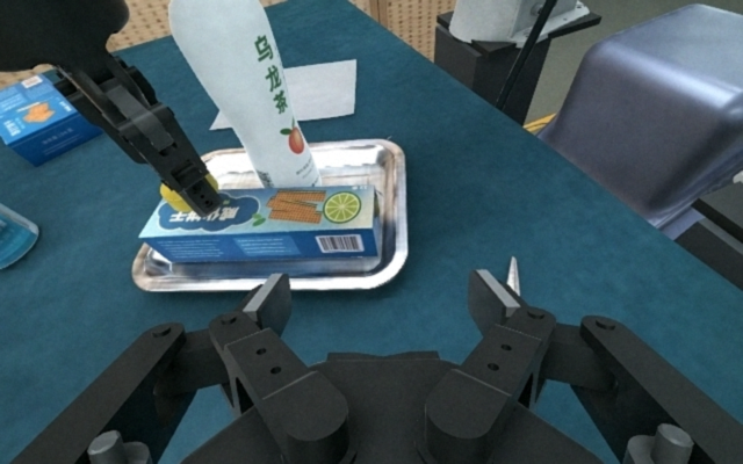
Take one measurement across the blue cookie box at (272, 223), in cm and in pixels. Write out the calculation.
Real size ≈ 21.2 cm
Edge pixels: (145, 227), (379, 220)
Apparent size = sqrt((379 - 145)^2 + (227 - 220)^2) = 234 px
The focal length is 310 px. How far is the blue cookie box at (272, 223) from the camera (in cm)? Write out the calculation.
Distance from the camera = focal length * real size / apparent size = 310 * 21.2 / 234 = 28.1 cm
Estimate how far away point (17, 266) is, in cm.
33.2
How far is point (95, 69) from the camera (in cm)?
15.0
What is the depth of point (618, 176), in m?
0.451
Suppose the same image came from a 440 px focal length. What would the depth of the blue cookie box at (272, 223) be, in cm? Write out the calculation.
Distance from the camera = focal length * real size / apparent size = 440 * 21.2 / 234 = 39.9 cm
